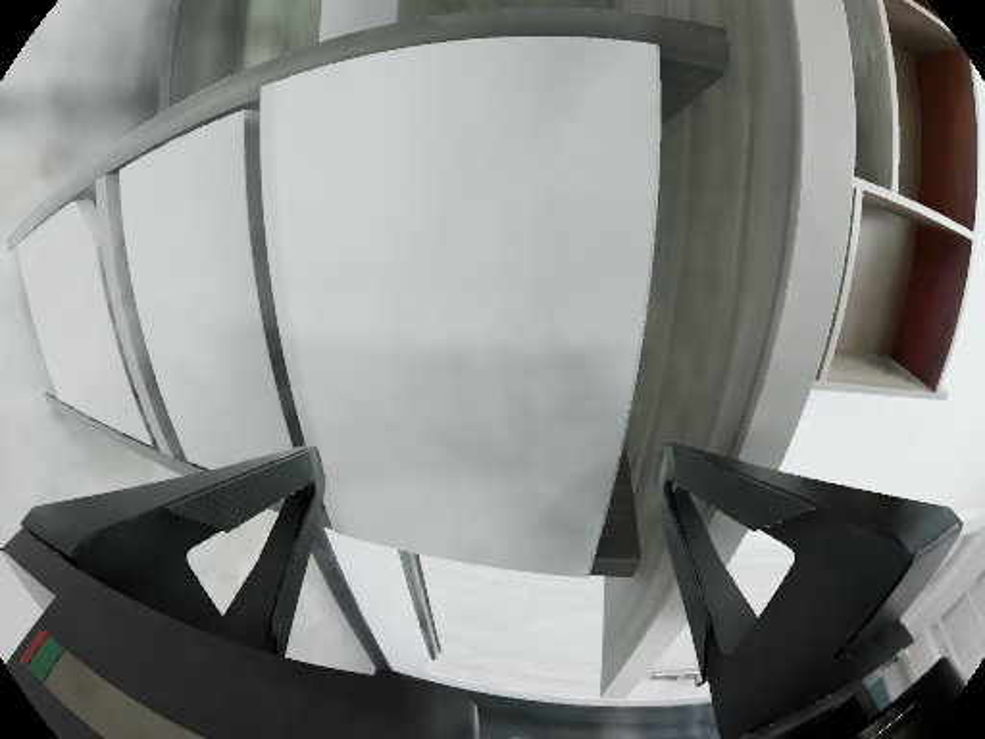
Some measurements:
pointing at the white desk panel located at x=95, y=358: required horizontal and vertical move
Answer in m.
left 0.323 m, up 0.001 m

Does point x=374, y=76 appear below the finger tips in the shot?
no

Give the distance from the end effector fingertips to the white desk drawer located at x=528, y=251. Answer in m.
~0.062 m

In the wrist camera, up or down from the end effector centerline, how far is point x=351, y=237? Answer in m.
up 0.063 m

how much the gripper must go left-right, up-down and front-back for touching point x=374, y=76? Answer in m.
left 0.034 m, up 0.112 m, forward 0.025 m

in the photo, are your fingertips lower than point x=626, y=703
no

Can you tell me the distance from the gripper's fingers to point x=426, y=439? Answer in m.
~0.041 m

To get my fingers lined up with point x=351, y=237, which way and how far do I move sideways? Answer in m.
left 0.043 m

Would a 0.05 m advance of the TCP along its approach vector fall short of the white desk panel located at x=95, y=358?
yes

